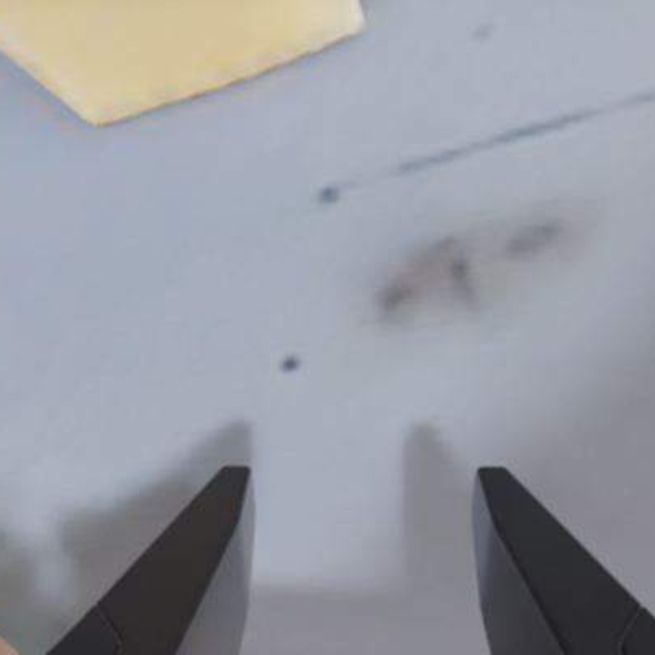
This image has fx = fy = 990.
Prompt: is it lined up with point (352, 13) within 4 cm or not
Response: No

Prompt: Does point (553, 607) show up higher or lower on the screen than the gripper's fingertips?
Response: Lower

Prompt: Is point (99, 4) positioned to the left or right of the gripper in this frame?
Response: Left

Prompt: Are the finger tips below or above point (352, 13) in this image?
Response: Below

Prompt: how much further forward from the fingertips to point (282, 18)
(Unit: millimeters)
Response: 42 mm

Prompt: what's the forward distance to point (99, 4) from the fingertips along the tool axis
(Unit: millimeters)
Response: 44 mm

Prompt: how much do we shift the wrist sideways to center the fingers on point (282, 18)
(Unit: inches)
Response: 0.5 in left

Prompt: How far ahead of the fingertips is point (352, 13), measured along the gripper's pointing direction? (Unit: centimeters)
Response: 4.1 cm

